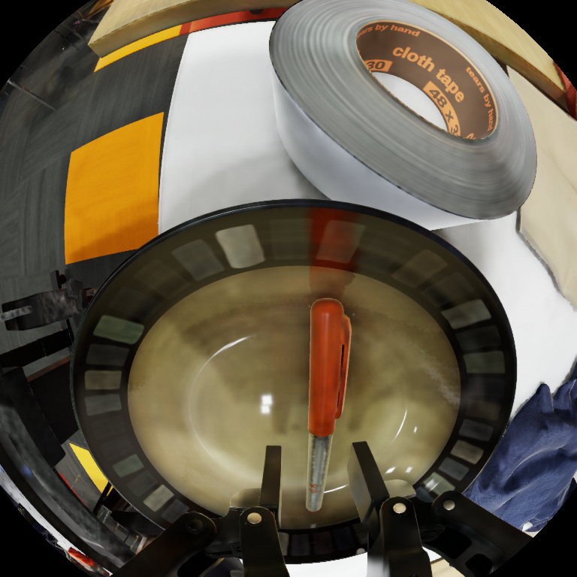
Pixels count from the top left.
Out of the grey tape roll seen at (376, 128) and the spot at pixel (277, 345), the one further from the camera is the spot at pixel (277, 345).
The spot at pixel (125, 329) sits 8cm from the camera.
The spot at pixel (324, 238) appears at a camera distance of 7cm.
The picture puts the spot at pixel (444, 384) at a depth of 10cm.
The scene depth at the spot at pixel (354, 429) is 11cm.
